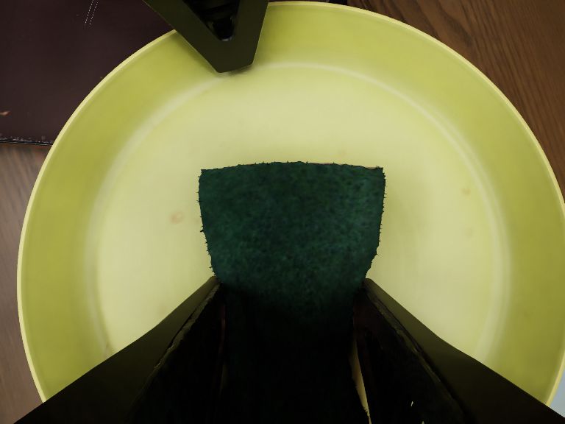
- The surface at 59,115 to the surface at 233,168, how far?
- 20.8 cm.
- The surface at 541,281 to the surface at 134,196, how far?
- 15.4 cm.
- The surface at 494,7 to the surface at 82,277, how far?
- 31.8 cm.
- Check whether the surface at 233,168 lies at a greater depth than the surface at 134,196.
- No.
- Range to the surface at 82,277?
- 12.5 cm.
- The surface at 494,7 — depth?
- 24.3 cm.
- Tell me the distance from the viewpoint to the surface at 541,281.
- 11.5 cm.
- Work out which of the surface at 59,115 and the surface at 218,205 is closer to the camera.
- The surface at 218,205.
